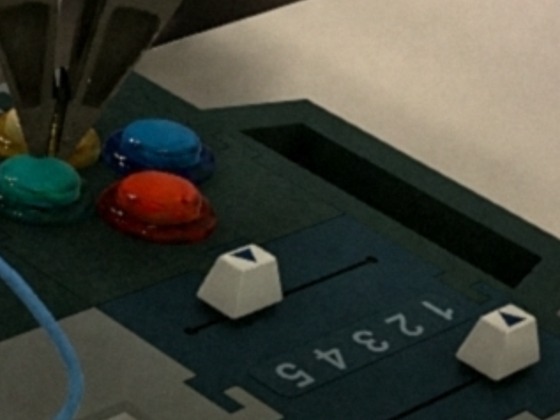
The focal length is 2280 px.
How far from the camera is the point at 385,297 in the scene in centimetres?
61.7

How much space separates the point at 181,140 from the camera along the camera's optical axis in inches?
25.86

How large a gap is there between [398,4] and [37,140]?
43.3 centimetres

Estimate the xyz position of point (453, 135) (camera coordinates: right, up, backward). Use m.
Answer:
(0.069, 0.030, -0.909)

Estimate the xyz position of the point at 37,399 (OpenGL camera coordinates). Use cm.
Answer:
(-5.8, -4.5, -54.2)

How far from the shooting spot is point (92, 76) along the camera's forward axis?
0.601 metres

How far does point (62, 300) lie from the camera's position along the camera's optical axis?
584mm

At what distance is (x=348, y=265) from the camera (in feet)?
2.062

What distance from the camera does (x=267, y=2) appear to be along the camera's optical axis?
1.650 meters

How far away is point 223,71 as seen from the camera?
36.33 inches

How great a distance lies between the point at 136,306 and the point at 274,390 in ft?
0.157

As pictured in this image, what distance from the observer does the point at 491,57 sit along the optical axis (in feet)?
3.233

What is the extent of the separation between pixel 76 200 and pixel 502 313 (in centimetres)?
12.2

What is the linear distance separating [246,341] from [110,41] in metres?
0.086

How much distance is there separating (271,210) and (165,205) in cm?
3.9

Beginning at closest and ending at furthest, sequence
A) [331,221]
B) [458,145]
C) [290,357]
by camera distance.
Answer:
1. [290,357]
2. [331,221]
3. [458,145]

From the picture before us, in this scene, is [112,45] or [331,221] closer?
[112,45]

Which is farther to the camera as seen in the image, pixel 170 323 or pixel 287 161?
pixel 287 161

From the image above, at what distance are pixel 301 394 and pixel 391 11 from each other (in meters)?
0.467

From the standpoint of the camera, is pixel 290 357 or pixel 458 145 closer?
pixel 290 357

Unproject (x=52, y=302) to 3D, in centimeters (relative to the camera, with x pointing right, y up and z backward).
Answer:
(-5.8, -2.4, -58.3)

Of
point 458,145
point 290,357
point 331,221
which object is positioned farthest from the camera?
point 458,145

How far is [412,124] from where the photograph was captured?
91.1 centimetres
